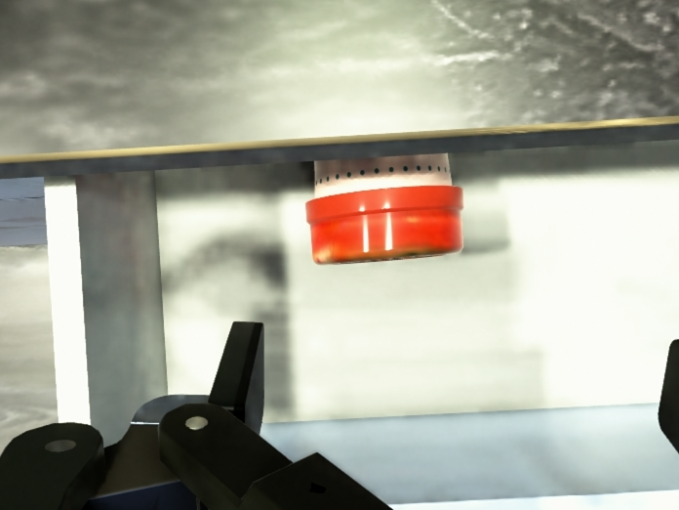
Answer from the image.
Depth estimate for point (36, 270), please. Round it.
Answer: about 42 inches
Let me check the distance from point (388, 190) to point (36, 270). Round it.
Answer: about 35 inches
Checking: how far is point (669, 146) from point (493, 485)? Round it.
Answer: about 9 inches
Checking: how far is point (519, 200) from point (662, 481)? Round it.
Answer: about 7 inches
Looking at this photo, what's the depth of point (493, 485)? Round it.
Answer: about 10 inches
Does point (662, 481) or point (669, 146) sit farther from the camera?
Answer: point (669, 146)
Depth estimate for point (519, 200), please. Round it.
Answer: about 15 inches
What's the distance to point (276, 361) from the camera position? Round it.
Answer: about 15 inches
